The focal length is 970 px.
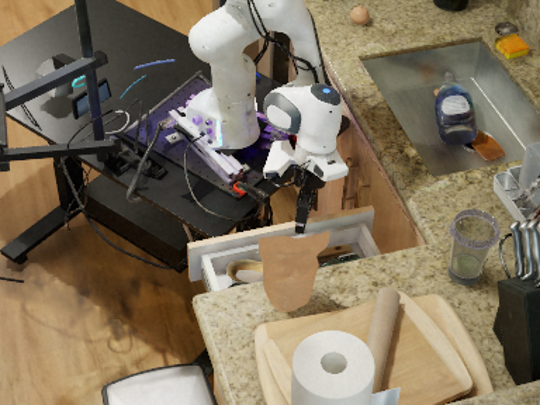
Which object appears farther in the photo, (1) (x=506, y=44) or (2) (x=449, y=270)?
(1) (x=506, y=44)

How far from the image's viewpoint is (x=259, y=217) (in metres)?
2.486

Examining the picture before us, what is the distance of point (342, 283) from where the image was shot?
6.995 ft

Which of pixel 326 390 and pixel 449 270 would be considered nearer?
pixel 326 390

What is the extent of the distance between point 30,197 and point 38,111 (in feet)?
2.851

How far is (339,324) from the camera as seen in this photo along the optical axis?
6.587ft

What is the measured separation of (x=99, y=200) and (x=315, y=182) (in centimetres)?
126.6

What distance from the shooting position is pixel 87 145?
2.028 meters

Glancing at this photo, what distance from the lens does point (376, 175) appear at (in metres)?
2.593

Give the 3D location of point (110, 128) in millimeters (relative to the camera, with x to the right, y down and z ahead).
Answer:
(-436, -202, 2653)

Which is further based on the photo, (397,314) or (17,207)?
(17,207)

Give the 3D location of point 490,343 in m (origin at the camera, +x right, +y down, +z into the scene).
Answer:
(0.462, 0.297, 2.024)

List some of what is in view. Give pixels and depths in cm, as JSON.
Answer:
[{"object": "clear blender cup", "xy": [478, 238], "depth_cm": 212.7}, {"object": "dark blue container", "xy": [456, 97], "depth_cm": 276.0}, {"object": "tan curved sheet", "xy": [287, 291], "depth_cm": 203.6}, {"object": "orange sponge", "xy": [521, 47], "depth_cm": 274.5}]

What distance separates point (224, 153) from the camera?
2.511 meters

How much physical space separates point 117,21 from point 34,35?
0.838 feet

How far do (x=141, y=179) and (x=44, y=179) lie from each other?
1164 mm

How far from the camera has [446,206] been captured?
7.596 feet

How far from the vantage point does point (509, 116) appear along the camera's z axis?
2759mm
